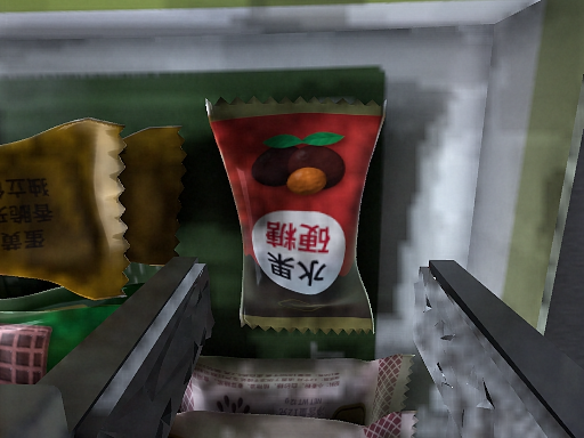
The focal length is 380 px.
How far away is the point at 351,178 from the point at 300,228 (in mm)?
18

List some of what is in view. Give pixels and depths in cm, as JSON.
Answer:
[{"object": "small red black candy", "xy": [268, 148], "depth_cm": 9.4}, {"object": "long gold snack stick", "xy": [76, 246], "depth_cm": 8.0}]

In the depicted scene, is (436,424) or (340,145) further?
(436,424)

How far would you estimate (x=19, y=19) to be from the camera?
0.277ft

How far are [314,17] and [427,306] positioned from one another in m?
0.066

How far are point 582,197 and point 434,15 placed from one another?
0.065 m

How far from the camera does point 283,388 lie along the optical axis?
11.1 cm

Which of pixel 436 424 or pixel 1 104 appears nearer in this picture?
pixel 1 104

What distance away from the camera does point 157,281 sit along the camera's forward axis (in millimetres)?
60

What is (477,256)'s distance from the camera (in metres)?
0.108

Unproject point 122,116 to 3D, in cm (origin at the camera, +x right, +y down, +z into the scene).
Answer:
(-4.7, -2.8, 10.6)

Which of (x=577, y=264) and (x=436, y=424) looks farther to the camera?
(x=436, y=424)

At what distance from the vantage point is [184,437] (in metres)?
0.098

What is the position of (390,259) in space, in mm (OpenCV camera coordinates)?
(30, 12, 115)

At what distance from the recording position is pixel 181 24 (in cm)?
8.9

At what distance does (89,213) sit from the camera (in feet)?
0.264

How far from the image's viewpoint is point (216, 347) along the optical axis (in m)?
0.126

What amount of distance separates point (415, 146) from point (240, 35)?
0.055 meters
